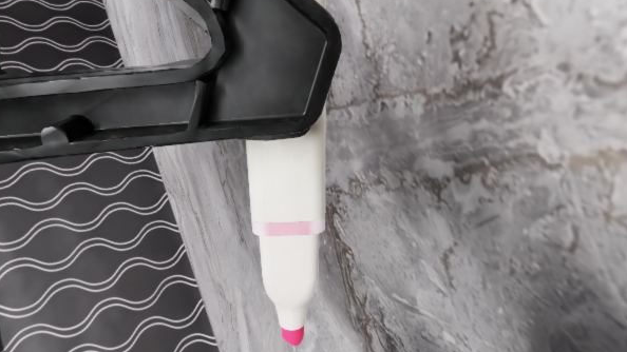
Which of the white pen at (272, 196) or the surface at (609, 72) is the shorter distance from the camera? That's the white pen at (272, 196).
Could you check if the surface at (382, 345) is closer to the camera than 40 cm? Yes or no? Yes
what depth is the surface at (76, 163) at Around 52 cm.
